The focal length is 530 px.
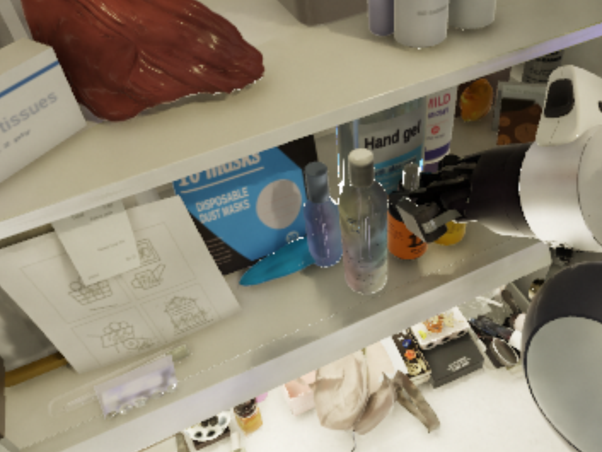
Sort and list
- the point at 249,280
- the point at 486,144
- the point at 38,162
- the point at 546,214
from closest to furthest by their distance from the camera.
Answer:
the point at 546,214
the point at 38,162
the point at 249,280
the point at 486,144

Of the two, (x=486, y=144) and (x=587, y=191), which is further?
(x=486, y=144)

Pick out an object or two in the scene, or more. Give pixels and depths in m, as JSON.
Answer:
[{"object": "blue-purple bottle", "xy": [319, 227], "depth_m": 0.560}, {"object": "crumpled taupe cloth", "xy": [362, 408], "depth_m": 0.924}]

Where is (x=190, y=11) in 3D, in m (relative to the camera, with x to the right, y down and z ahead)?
(-0.082, -0.159, 0.375)

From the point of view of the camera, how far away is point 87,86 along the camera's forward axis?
1.291 feet

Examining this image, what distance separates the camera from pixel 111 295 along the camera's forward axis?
0.50 metres

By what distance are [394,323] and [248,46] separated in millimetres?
344

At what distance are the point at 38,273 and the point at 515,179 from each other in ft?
1.28

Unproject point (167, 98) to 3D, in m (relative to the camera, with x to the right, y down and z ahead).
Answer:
(-0.102, -0.099, 0.397)

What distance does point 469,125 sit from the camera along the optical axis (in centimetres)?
75.8

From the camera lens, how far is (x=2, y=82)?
345 mm

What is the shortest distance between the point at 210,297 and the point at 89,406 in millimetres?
150

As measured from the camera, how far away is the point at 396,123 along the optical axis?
52.6 centimetres

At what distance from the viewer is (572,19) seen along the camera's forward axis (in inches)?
17.70

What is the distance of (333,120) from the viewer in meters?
0.40

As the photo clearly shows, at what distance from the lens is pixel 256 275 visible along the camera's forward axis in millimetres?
602

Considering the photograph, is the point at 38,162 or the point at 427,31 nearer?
the point at 38,162

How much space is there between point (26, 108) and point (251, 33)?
0.721 ft
